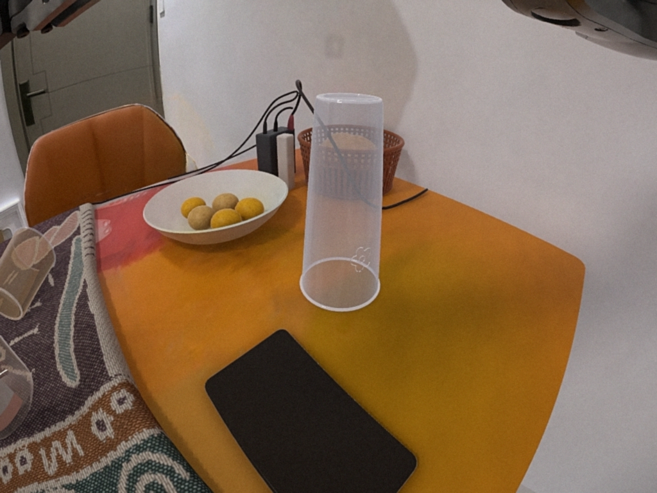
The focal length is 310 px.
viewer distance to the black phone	18.6 cm
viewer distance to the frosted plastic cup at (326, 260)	24.8 cm
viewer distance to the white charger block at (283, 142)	43.2 cm
